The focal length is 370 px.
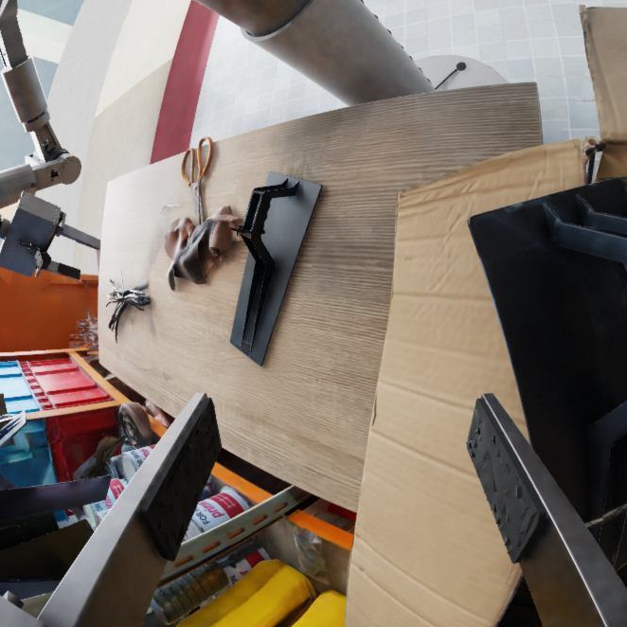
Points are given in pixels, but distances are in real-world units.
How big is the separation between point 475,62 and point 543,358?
950 mm

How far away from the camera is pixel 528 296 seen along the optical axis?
15.8 centimetres

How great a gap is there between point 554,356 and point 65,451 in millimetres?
1141

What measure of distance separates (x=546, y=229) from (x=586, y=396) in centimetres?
9.7

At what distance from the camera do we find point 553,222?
0.497 feet

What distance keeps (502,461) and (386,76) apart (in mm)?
608

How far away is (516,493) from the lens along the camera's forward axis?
0.241ft

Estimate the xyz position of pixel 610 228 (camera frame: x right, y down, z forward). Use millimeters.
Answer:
(147, -38, 137)

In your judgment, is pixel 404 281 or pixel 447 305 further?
pixel 404 281

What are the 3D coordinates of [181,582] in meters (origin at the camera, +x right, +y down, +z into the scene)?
(-0.221, 0.439, 0.466)

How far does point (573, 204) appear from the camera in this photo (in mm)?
155

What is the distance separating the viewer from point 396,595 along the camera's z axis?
0.26 m

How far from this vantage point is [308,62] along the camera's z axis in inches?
17.56

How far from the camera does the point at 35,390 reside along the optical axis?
0.91 meters

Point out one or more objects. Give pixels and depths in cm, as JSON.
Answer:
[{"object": "brown cloth rags", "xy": [188, 246], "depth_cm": 68.0}, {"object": "black ribbed panel", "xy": [595, 363], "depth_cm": 16.0}]

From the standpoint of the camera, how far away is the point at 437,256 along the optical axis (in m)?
0.27

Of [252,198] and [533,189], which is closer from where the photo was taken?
[533,189]

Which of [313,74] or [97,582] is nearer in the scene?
[97,582]
